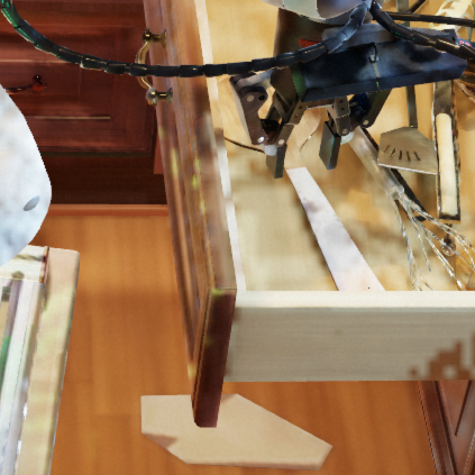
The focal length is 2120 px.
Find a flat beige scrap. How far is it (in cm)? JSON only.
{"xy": [271, 437], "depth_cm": 258.6}
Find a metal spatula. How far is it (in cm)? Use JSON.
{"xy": [405, 137], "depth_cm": 183.0}
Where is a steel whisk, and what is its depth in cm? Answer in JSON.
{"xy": [372, 165], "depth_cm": 178.7}
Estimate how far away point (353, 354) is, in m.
1.64
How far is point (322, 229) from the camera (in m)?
1.75
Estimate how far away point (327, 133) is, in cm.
175.2
